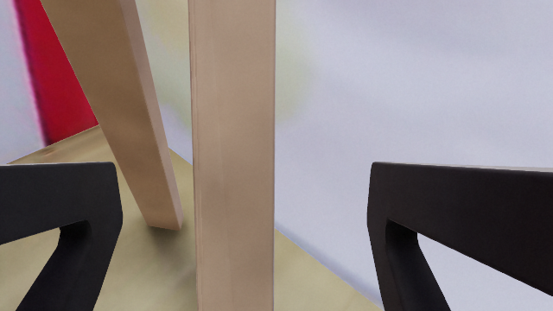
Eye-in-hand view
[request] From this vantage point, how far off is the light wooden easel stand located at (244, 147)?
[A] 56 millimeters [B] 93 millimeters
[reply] [B]
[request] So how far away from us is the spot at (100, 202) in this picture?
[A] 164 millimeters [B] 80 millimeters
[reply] [B]
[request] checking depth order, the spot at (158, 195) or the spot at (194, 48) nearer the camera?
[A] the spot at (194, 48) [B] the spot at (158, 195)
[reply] [A]
